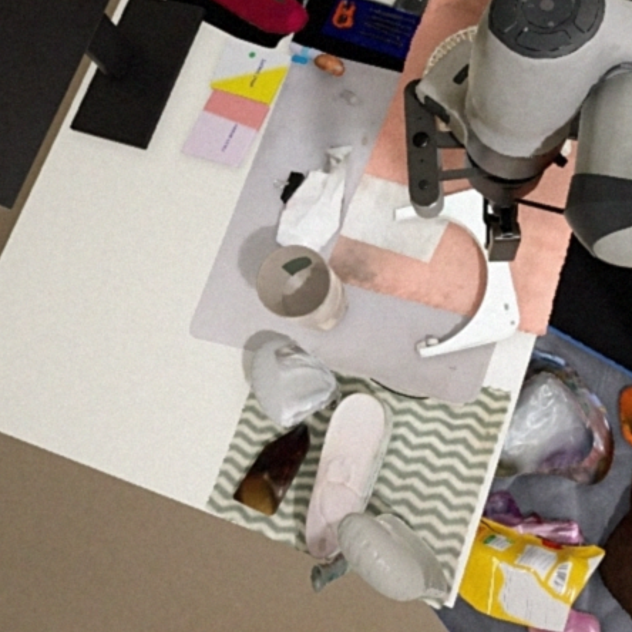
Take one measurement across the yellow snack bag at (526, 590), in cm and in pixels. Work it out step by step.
Physical span ≈ 12.7 cm
Edges: (518, 623), (539, 539)
Span in the image = √((539 − 518)² + (623 − 539)²) = 87 px
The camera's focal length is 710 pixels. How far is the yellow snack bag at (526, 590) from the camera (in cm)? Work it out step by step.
Distance = focal length × physical span ÷ span in the image = 710 × 12.7 ÷ 87 = 103.6 cm
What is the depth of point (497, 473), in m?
1.11
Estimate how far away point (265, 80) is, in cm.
102.4
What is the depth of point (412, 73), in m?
1.00
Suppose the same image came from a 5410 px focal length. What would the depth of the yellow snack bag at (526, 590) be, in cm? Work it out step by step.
Distance = focal length × physical span ÷ span in the image = 5410 × 12.7 ÷ 87 = 789.7 cm
